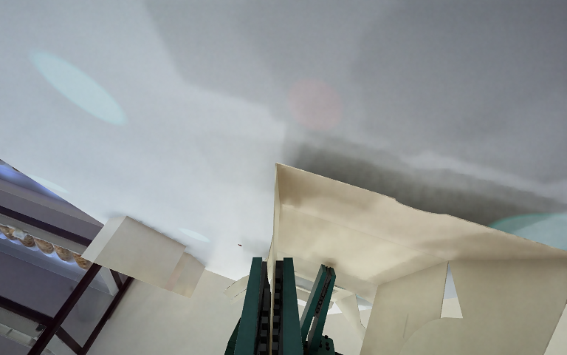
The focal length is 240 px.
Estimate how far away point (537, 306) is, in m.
0.093
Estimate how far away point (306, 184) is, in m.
0.116
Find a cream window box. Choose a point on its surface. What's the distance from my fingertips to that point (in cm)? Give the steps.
Where the fingertips would meet: at (273, 275), depth ≈ 11.2 cm
Cream window box: at (145, 257), depth ≈ 41.9 cm
Ahead = object depth - fingertip depth = 41.9 - 11.2 = 30.7 cm
Right of the fingertips ≈ -23.4 cm
Down from the fingertips ≈ 9.2 cm
Total distance = √(ahead² + right² + down²) = √(30.7² + (-23.4)² + 9.2²) = 39.7 cm
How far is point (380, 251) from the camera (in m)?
0.189
